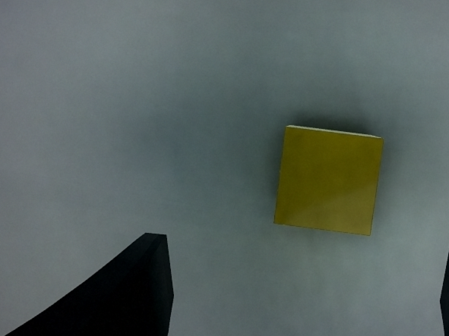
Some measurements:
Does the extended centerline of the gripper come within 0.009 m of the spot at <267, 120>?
nope

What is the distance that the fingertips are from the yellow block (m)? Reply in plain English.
The straight-line distance between the gripper tips and the yellow block is 0.072 m.

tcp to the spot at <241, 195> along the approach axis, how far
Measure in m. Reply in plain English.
Measured along the approach axis, the fingertips are short of the spot at <241, 195> by 0.104 m.

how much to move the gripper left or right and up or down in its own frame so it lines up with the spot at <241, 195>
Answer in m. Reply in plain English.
The in-plane displacement from the gripper axis to the spot at <241, 195> amounts to 0.034 m to the left and 0.040 m down.

